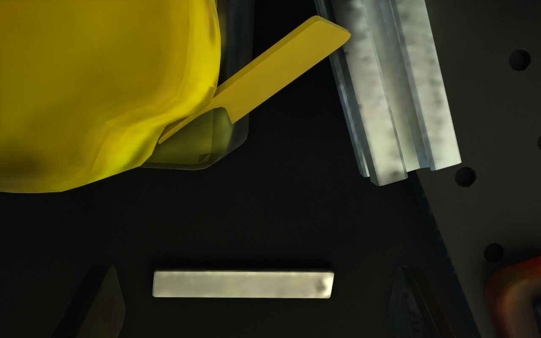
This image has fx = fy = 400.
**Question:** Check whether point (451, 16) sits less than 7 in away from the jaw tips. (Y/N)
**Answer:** Y

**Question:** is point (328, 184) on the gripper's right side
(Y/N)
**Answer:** Y

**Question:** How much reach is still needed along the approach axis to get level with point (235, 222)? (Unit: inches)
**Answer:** ~0.3 in

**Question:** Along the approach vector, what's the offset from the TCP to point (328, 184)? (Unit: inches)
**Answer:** ~0.5 in

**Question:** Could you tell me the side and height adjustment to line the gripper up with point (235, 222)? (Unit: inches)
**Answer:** left: 0.3 in, up: 0.4 in

